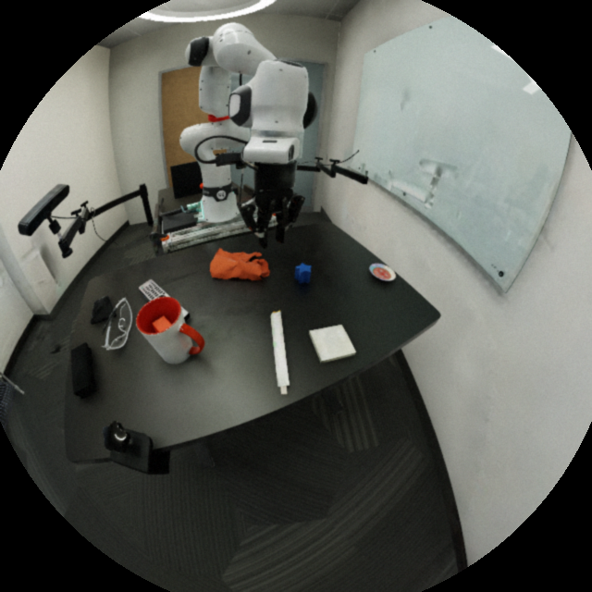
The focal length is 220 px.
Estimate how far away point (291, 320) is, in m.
0.50
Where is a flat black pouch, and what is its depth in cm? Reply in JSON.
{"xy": [104, 307], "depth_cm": 44.2}
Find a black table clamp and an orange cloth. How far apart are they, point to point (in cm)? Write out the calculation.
Black table clamp: pixel (132, 454), depth: about 21.0 cm
Orange cloth: pixel (220, 265), depth: about 57.9 cm
Difference across the image: about 33.1 cm
Depth difference = 57.9 - 21.0 = 36.9 cm
Straight-line distance = sqrt(difference across the image^2 + depth difference^2) = sqrt(33.1^2 + 36.9^2) = 49.6 cm
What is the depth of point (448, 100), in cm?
56.6
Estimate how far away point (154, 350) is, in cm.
39.9
